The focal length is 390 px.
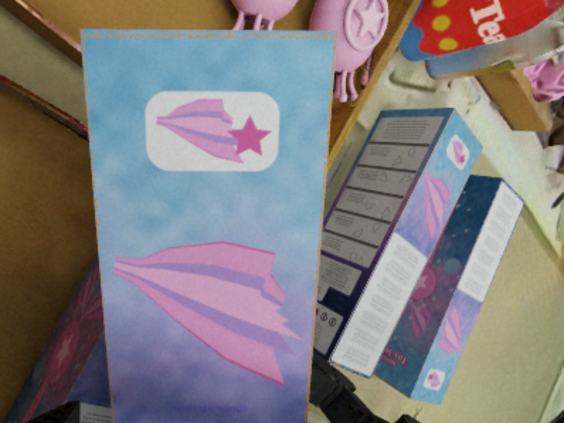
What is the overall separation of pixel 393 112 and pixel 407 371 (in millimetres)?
346

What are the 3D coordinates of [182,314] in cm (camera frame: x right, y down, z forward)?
(-4.1, 4.1, 15.0)

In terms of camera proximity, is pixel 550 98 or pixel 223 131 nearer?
pixel 223 131

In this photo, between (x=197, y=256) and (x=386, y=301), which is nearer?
(x=197, y=256)

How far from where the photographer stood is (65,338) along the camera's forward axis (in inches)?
11.92

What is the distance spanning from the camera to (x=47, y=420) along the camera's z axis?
0.138 meters

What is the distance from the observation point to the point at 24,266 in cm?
30.6

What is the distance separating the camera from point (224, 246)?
0.476 ft

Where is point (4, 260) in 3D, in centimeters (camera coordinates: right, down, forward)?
(-23.6, 4.2, 29.6)

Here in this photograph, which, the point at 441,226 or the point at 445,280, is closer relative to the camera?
the point at 441,226

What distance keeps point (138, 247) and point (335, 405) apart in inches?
8.60

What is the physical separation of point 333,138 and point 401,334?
307 mm

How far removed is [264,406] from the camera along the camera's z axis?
0.551 ft

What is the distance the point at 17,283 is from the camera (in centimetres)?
30.5

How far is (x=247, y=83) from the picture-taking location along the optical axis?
13.0 centimetres

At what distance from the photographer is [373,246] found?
0.457 meters

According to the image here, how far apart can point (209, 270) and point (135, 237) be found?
0.031 metres
